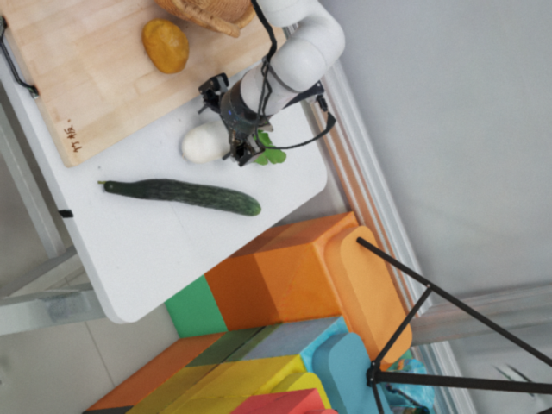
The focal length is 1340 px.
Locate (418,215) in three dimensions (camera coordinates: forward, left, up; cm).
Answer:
(266.9, -28.4, -1.6)

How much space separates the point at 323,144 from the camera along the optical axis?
2.735 m

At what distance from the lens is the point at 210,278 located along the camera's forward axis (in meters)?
2.743

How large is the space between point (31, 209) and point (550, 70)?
38.34 inches

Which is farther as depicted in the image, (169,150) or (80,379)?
(80,379)

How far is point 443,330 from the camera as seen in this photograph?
8.750ft

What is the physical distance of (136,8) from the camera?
2.122m

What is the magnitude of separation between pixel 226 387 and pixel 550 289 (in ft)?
2.072

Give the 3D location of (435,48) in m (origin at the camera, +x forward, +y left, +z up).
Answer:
(2.491, -0.297, 0.294)

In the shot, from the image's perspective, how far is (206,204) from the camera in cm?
214.9

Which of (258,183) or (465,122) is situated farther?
(465,122)

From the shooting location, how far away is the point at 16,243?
259.3cm

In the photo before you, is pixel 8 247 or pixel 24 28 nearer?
pixel 24 28

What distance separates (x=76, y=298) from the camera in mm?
2071

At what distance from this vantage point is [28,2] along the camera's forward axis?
195.9 cm

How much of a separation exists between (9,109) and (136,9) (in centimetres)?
60.5

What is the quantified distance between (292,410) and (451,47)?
745mm
